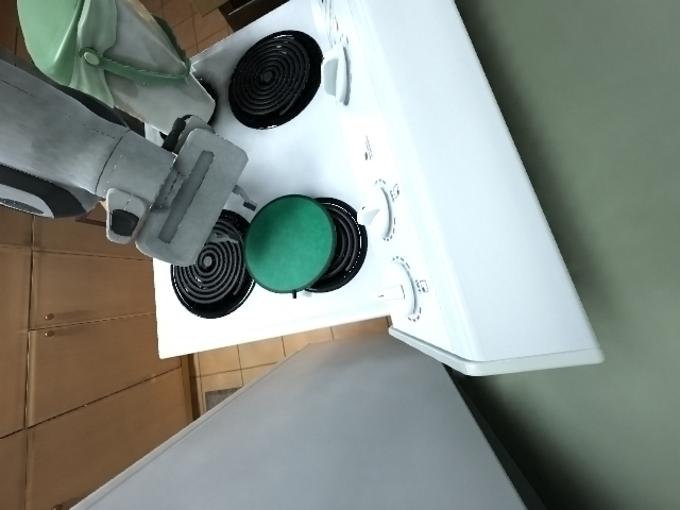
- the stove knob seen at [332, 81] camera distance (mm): 223
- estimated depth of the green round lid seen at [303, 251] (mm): 382
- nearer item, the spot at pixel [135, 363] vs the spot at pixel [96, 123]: spot at pixel [96, 123]
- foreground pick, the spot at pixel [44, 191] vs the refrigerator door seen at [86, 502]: spot at pixel [44, 191]
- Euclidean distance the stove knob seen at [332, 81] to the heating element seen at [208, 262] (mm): 419
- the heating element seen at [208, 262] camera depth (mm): 457
